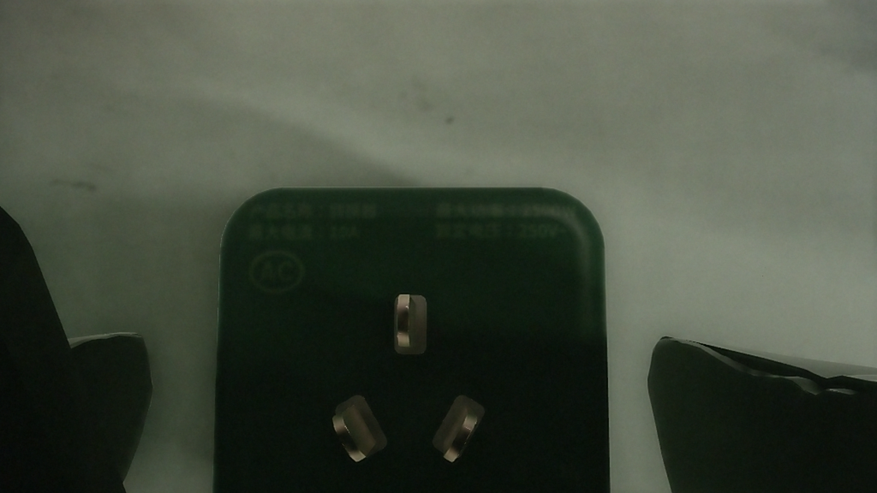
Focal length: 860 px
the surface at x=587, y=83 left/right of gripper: right
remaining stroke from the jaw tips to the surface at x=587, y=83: 67 millimeters
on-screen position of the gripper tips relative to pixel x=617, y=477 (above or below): above
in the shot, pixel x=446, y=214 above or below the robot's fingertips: above
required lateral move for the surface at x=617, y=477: right
